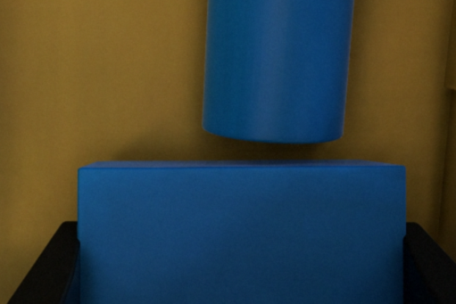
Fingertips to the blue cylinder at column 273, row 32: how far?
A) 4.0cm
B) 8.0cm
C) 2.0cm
A)
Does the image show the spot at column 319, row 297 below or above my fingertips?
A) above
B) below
B)
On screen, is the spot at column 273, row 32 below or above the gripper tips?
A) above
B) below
A)
